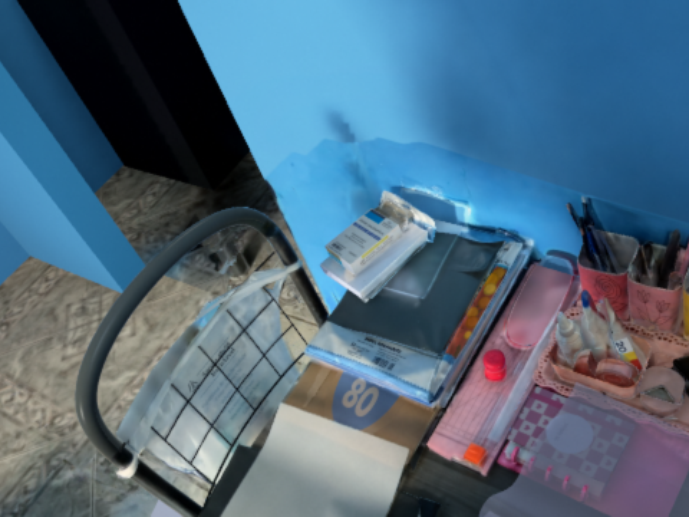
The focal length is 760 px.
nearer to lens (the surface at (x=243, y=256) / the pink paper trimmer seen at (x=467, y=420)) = pink paper trimmer seen at (x=467, y=420)
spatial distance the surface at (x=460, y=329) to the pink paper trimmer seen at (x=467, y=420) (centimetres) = 13
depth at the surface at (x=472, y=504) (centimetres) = 100
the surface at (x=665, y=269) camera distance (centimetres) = 105
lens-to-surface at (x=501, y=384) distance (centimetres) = 109
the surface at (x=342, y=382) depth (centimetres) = 115
